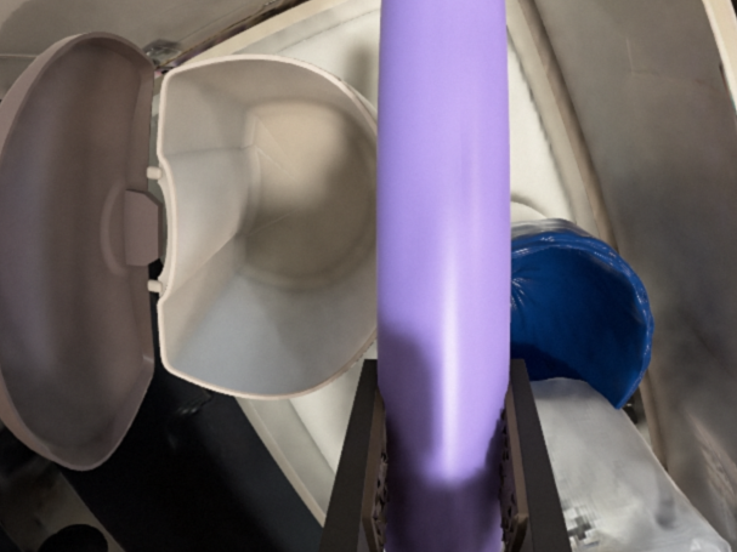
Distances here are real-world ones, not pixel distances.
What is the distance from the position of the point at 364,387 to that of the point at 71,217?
29.4 cm

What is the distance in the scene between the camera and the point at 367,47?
1.783 ft

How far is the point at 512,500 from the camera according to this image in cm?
9.7

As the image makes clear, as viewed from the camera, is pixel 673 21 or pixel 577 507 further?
pixel 577 507

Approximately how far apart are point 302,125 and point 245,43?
11.8 centimetres

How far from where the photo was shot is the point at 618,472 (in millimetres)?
332

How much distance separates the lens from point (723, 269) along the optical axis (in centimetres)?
26.8

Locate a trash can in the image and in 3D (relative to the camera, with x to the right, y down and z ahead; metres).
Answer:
(288,303), at (-0.091, 0.032, 0.581)

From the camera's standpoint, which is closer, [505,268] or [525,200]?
[505,268]

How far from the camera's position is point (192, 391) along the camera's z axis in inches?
28.73

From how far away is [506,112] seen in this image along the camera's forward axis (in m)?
0.11

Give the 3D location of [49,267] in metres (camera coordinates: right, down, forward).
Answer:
(-0.214, -0.001, 0.301)

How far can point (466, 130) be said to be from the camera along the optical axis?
0.11m

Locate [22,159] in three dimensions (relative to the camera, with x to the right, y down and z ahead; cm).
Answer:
(-20.2, -6.1, 24.7)

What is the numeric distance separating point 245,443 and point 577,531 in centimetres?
56.0

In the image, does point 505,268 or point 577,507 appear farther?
point 577,507

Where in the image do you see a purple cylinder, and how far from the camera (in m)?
(449,493), 0.113 m

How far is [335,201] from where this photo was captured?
0.57 metres

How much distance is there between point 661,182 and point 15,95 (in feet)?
1.32
